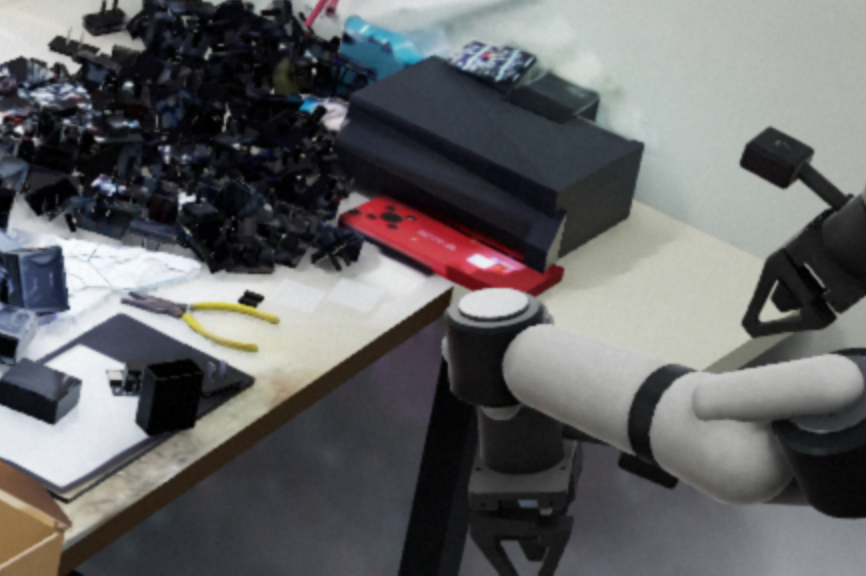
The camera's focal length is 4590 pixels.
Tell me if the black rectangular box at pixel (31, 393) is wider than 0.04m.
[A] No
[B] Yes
B
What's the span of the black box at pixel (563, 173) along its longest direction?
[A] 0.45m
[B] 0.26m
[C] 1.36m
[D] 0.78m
B
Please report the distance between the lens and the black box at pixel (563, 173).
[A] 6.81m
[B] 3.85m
B
